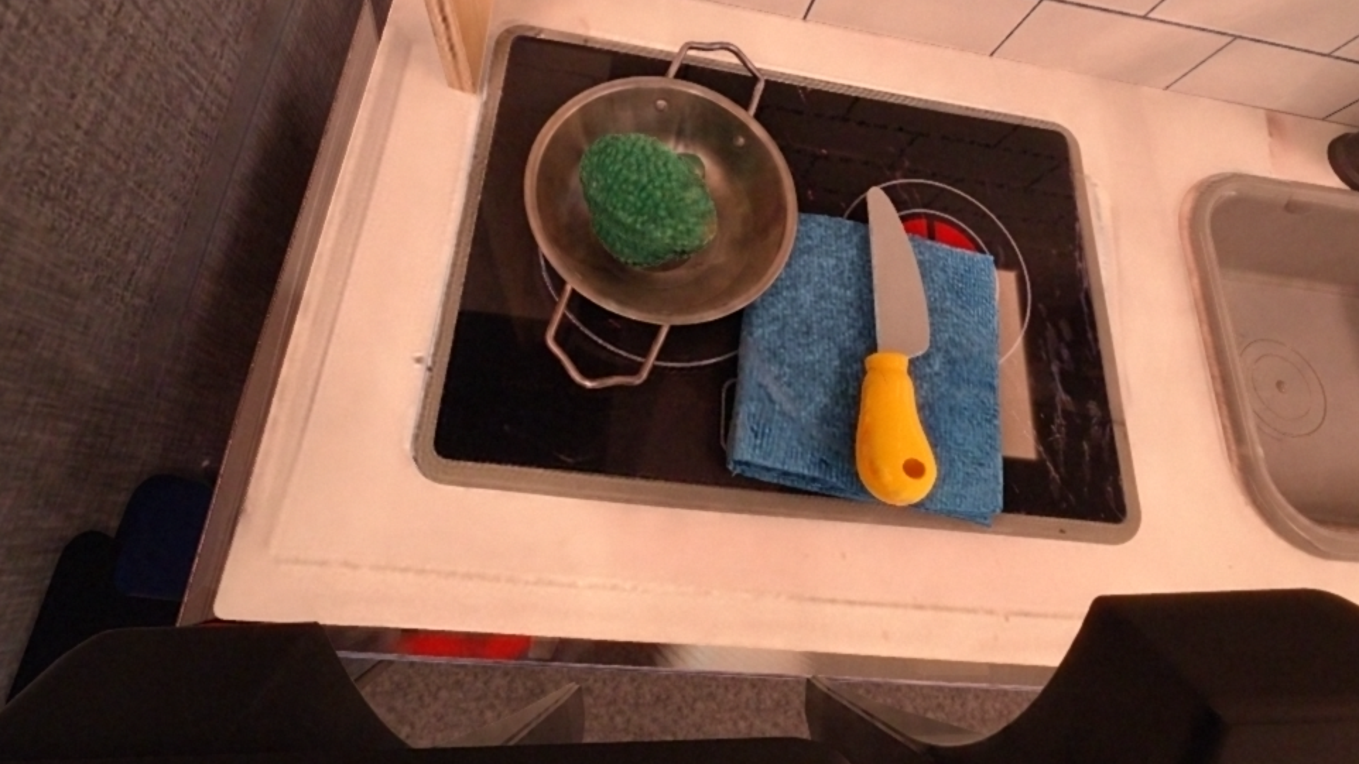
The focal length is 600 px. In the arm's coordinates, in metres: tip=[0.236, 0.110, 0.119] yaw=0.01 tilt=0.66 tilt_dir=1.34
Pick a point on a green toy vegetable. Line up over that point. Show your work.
Green toy vegetable: pixel (644, 184)
Going straight down, the gripper lands at: (675, 669)
Offset right in the picture ≈ -0.007 m
Offset up in the picture ≈ 0.145 m
Picture right, in the arm's axes = (cos(yaw), sin(yaw)) = (cos(0.01), sin(0.01)) = (1.000, 0.010)
Picture up, in the arm's axes = (-sin(yaw), cos(yaw)) = (-0.010, 1.000)
Move = offset right × picture right + offset up × picture up = -0.007 × (1.000, 0.010) + 0.145 × (-0.010, 1.000) = (-0.008, 0.145) m
New position = tip + move = (0.236, 0.110) + (-0.008, 0.145) = (0.228, 0.255) m
Distance to move = √((-0.008)² + 0.145²) = 0.145 m
Lined up already (within 0.02 m)? 0.145 ≥ 0.02, so no
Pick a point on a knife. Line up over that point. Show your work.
Knife: pixel (896, 431)
Going straight down, the gripper lands at: (675, 669)
Offset right in the picture ≈ 0.080 m
Offset up in the picture ≈ 0.066 m
Picture right, in the arm's axes = (cos(yaw), sin(yaw)) = (cos(0.01), sin(0.01)) = (1.000, 0.010)
Picture up, in the arm's axes = (-sin(yaw), cos(yaw)) = (-0.010, 1.000)
Move = offset right × picture right + offset up × picture up = 0.080 × (1.000, 0.010) + 0.066 × (-0.010, 1.000) = (0.079, 0.067) m
New position = tip + move = (0.236, 0.110) + (0.079, 0.067) = (0.315, 0.177) m
Distance to move = √(0.079² + 0.067²) = 0.104 m
Lined up already (within 0.02 m)? 0.104 ≥ 0.02, so no
